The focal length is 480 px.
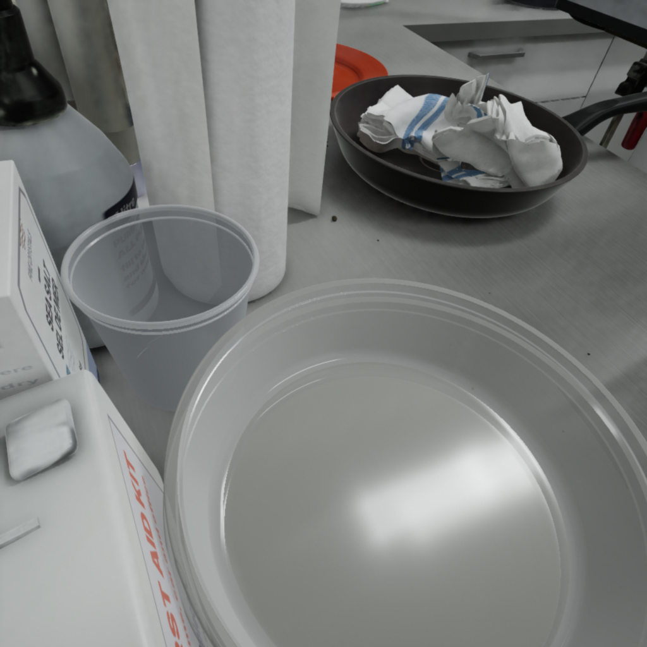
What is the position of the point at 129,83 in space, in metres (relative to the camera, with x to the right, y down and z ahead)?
(-0.126, -0.155, 0.311)

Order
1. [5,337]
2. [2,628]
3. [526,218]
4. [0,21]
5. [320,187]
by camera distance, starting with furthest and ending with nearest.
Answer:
1. [526,218]
2. [320,187]
3. [0,21]
4. [5,337]
5. [2,628]

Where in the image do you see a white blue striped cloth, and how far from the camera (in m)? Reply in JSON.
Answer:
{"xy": [501, 127], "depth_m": 0.491}

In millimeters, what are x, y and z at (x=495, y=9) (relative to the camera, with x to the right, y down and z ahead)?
(442, -811, 1237)

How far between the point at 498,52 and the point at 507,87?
4.88 inches

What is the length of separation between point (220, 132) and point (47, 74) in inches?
3.90

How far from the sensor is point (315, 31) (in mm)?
400

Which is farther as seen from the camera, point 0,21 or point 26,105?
point 26,105

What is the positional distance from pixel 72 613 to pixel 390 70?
913mm

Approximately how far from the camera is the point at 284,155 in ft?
1.16

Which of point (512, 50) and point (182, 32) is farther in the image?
point (512, 50)

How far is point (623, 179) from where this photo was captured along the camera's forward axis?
64.9 centimetres

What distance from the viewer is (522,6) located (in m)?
1.28

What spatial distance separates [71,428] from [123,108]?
1.203 ft

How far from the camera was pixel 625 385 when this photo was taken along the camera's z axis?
0.40 meters

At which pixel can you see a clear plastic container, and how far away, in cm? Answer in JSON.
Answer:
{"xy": [182, 280], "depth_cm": 36.2}

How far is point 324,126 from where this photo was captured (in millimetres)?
451

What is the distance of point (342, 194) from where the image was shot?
55.8cm

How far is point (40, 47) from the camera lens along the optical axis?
45.1 centimetres
